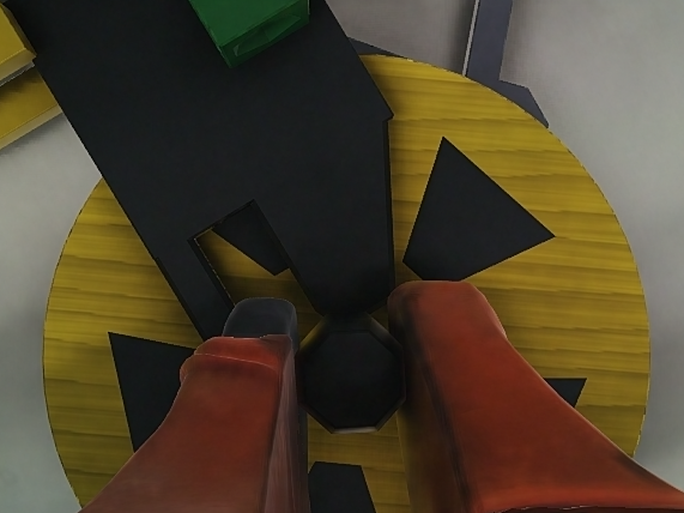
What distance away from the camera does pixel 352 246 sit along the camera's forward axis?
0.458 ft

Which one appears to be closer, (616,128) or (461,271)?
(461,271)

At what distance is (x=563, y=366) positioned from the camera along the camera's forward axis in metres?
0.143

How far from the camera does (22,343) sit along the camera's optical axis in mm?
205

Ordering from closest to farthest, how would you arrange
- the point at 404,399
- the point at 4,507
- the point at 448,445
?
the point at 448,445
the point at 404,399
the point at 4,507

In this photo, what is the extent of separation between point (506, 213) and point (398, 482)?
0.038 m

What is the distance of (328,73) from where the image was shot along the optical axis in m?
0.140

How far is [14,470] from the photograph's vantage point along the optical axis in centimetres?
20.5

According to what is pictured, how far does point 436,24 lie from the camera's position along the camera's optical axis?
207 millimetres

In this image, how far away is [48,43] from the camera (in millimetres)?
139

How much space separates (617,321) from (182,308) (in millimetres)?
57

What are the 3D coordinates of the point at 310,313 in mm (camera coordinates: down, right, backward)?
(7, -4, -143)

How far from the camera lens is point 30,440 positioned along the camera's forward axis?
0.205 m

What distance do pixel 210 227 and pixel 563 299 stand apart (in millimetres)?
47

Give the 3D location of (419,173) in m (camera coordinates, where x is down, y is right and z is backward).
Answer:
(-0.011, 0.010, -0.143)

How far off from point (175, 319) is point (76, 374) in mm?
15

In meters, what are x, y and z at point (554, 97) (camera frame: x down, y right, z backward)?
(-0.030, 0.040, -0.207)

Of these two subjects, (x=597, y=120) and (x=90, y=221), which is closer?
(x=90, y=221)

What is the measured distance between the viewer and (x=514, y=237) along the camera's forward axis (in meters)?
0.143

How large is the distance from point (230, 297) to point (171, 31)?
0.035 metres

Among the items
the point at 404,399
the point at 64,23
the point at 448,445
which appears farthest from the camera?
the point at 64,23

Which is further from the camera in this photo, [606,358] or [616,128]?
[616,128]

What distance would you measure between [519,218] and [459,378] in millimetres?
49
